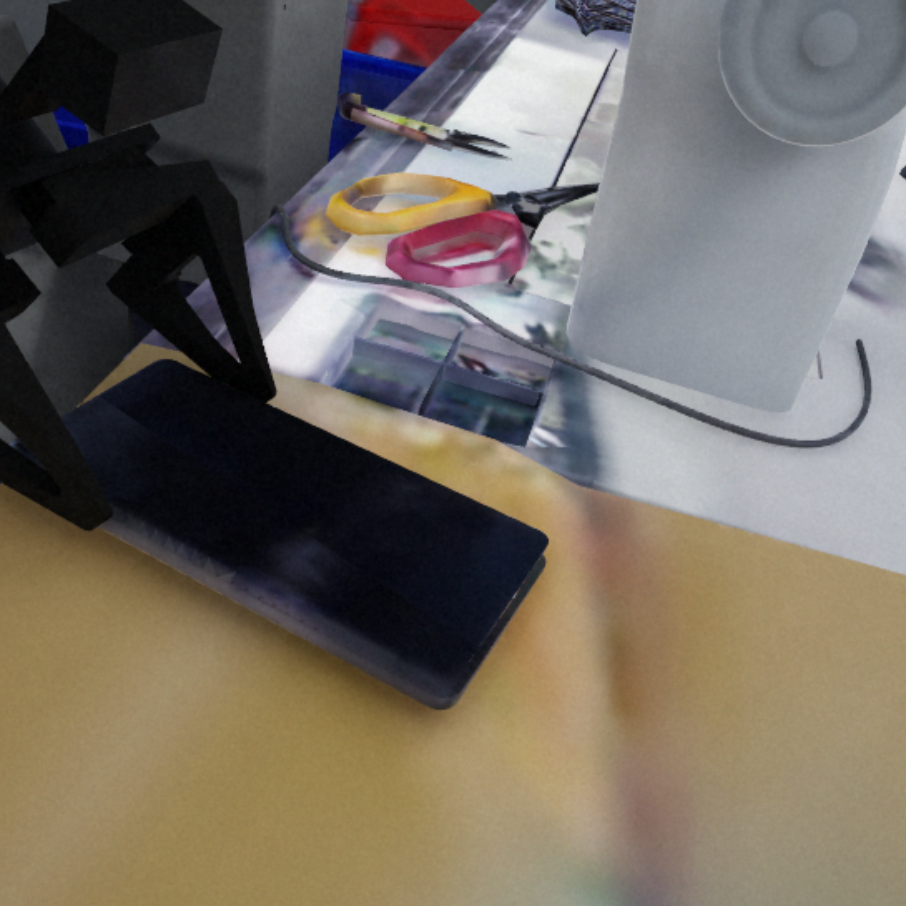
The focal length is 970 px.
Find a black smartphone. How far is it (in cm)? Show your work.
Location: (398, 534)
Edge pixels: (86, 402), (505, 630)
Size in pixels = √((505 - 86)² + (630 - 402)²) = 477 px
Physical size ≈ 17.1 cm
Depth = focal length · physical size / size in pixels = 970 · 17.1 / 477 = 34.8 cm
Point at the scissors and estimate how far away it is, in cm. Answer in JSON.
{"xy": [489, 215], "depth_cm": 56.7}
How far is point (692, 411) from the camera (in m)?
0.467
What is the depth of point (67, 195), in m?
0.305
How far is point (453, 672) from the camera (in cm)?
29.2
